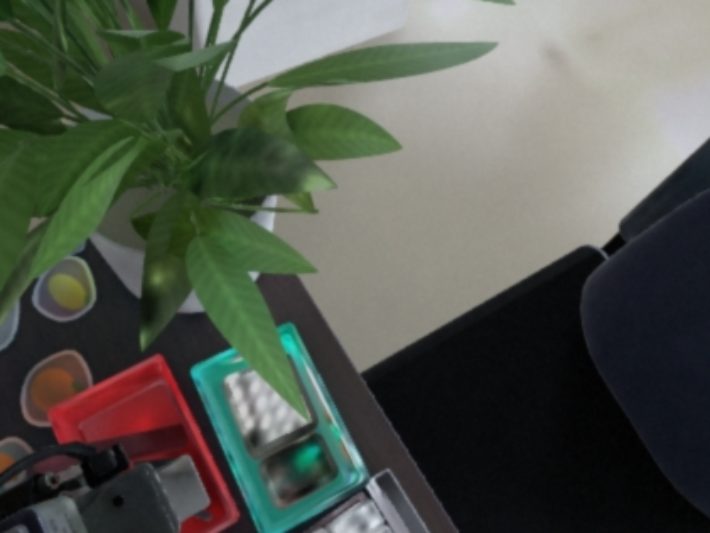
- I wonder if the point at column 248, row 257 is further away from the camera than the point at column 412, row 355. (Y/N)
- N
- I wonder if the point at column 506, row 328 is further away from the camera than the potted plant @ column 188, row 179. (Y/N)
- Y
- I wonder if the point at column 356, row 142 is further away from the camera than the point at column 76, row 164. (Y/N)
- Y
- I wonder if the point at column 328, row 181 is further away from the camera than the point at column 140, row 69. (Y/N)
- Y
